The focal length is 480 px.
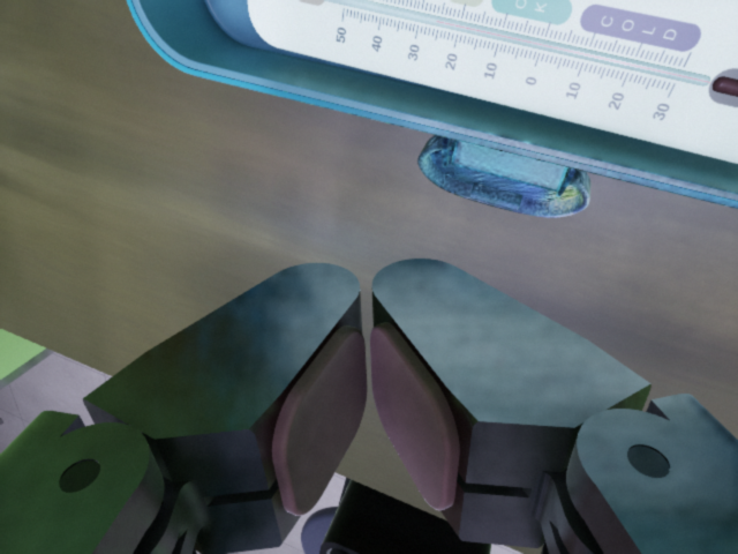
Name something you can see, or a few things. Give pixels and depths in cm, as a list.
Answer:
- teal box (461, 159): 12.4 cm

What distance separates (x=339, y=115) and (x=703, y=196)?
0.635 ft

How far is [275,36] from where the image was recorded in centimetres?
13.0

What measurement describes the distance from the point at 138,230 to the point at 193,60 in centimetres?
25.9

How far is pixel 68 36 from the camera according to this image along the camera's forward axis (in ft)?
0.971

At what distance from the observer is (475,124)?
0.388 ft

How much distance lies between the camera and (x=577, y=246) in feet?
0.829

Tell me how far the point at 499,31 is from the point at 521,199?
56 millimetres

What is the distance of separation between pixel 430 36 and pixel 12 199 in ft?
1.344

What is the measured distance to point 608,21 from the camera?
104 millimetres

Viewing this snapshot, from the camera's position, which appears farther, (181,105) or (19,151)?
(19,151)

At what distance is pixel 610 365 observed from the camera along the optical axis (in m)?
0.079

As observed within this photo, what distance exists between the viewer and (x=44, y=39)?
0.303m

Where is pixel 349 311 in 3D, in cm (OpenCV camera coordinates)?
(-0.4, 0.7, 9.5)

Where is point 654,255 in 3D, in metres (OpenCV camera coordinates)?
(0.143, -0.011, 0.242)

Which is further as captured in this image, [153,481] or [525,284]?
[525,284]

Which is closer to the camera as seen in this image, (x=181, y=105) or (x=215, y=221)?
(x=181, y=105)

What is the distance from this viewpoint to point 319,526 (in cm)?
101.3
